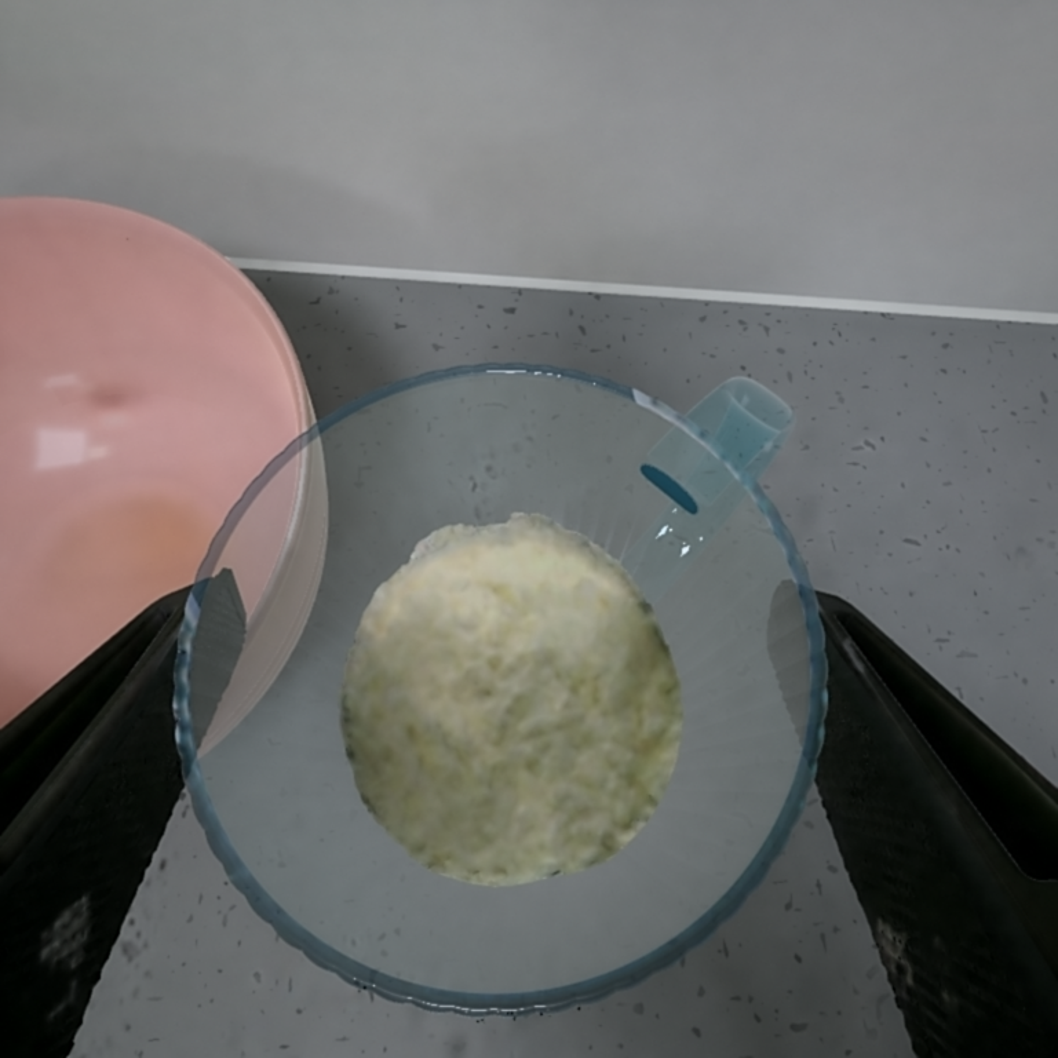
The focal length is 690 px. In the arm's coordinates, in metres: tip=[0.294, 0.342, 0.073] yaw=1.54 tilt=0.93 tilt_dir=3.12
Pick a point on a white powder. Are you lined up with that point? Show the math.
White powder: pixel (471, 645)
Going straight down, the gripper lands at: (511, 651)
Error right in the image ≈ -0.008 m
Error up in the image ≈ 0.001 m
Image right, in the arm's axes = (cos(yaw), sin(yaw)) = (cos(1.54), sin(1.54)) = (0.031, 1.000)
Image up, in the arm's axes = (-sin(yaw), cos(yaw)) = (-1.000, 0.031)
Move = error right × image right + error up × image up = -0.008 × (0.031, 1.000) + 0.001 × (-1.000, 0.031) = (-0.001, -0.008) m
Goal = tip + move = (0.294, 0.342) + (-0.001, -0.008) = (0.293, 0.334) m
Distance to move = √((-0.001)² + (-0.008)²) = 0.008 m
Lined up (within 0.02 m)? 0.008 < 0.02, so yes
